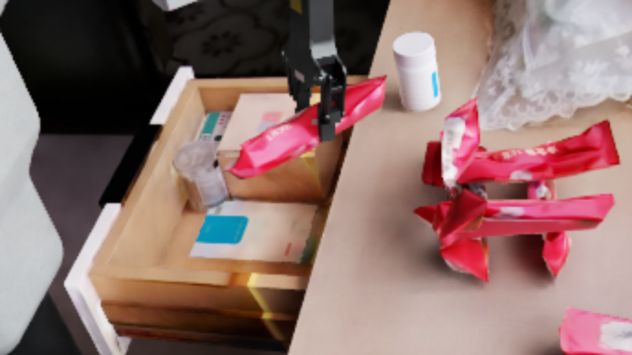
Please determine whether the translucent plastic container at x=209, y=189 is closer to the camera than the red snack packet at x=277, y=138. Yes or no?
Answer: No
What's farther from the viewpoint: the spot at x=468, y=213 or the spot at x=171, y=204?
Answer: spot at x=171, y=204
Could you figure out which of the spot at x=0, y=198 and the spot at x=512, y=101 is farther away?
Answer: spot at x=512, y=101
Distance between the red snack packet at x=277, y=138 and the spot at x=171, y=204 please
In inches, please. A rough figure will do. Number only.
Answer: 14
